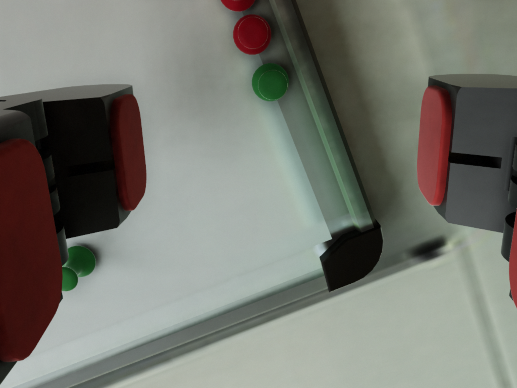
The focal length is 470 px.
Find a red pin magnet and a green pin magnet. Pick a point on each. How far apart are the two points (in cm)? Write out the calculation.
Red pin magnet: at (245, 32), depth: about 17.2 cm
Green pin magnet: at (274, 76), depth: about 17.7 cm
Difference across the image: about 1.8 cm
Depth difference = 17.7 - 17.2 = 0.5 cm
Distance = sqrt(difference across the image^2 + depth difference^2) = sqrt(1.8^2 + 0.5^2) = 1.9 cm
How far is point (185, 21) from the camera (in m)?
0.190
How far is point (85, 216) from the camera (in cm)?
13.2
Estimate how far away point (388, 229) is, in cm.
24.1
